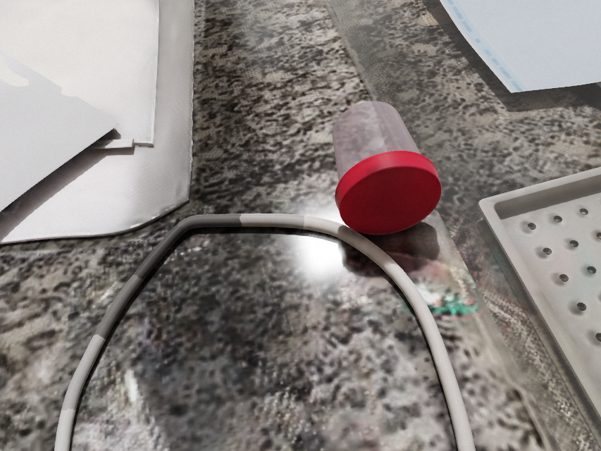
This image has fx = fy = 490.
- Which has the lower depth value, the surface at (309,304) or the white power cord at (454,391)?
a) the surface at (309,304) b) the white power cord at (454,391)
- b
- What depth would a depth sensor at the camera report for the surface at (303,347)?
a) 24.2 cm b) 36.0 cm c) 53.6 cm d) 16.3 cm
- a
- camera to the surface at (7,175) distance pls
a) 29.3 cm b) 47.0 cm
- a
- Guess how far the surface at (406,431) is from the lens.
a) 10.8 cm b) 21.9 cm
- b
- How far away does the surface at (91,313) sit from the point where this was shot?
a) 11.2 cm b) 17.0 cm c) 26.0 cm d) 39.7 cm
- c
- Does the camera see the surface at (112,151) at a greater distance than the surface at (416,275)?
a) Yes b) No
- a
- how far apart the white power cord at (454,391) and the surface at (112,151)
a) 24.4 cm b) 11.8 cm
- a
